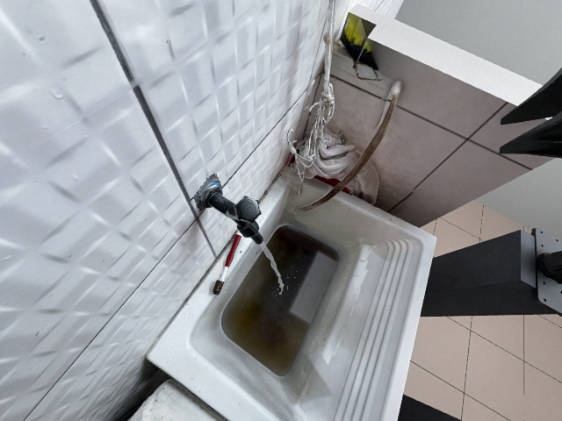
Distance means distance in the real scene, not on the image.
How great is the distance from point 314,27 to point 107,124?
341 mm

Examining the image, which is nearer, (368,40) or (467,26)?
(368,40)

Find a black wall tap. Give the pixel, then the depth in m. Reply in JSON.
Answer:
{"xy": [209, 194], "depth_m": 0.291}

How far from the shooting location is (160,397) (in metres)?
0.378

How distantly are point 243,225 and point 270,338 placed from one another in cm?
46.2

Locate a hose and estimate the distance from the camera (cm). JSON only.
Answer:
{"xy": [392, 96], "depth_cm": 44.7}

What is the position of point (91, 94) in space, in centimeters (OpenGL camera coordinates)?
(-10.1, 6.2, -12.3)

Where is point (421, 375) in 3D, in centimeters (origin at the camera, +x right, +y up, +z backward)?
(78.7, -92.5, -127.7)

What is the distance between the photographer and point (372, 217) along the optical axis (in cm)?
63.1

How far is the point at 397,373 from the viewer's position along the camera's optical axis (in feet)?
1.550

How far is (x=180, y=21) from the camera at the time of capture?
5.77 inches

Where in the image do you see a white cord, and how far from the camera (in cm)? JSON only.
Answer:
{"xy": [326, 105], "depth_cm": 41.5}

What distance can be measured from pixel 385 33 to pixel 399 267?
533mm

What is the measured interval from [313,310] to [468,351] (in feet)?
4.474

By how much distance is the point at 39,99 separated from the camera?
4.11 inches

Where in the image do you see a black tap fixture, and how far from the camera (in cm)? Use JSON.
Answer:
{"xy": [248, 213], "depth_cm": 25.7}

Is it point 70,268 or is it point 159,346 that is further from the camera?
point 159,346

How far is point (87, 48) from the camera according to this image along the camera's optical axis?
11.1 cm

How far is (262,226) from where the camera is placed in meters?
0.567

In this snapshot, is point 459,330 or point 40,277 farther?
point 459,330

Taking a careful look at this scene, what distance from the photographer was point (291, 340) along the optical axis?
632 millimetres
